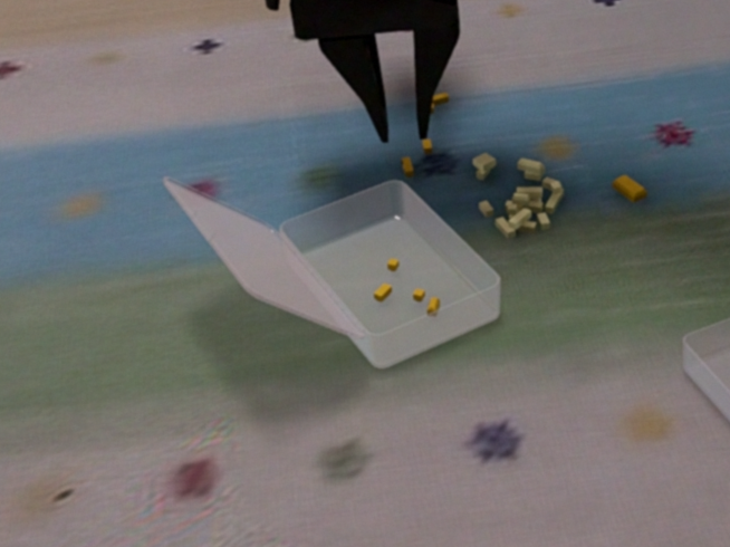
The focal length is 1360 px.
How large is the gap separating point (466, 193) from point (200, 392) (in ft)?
0.569

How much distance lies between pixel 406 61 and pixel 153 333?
24.6 cm

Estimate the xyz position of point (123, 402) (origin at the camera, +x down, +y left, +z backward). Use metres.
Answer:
(0.054, 0.101, -0.570)

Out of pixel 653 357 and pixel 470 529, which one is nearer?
pixel 470 529

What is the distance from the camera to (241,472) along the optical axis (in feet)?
1.746

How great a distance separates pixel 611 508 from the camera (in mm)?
498

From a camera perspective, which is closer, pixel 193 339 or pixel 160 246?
pixel 193 339

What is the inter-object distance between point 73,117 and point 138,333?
193 millimetres

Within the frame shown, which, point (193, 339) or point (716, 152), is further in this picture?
point (716, 152)

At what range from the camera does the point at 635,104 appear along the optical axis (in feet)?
2.324

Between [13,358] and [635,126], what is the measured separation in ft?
1.070

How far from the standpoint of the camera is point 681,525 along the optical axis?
19.25 inches

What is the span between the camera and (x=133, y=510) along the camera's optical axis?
0.523m

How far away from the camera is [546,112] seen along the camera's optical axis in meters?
0.711

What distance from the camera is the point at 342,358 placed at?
578 mm

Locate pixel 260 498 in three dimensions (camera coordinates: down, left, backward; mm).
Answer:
(86, 40, -521)

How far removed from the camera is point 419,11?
58.4cm

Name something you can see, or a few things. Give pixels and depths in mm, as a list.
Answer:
- translucent box (342, 274): 620 mm
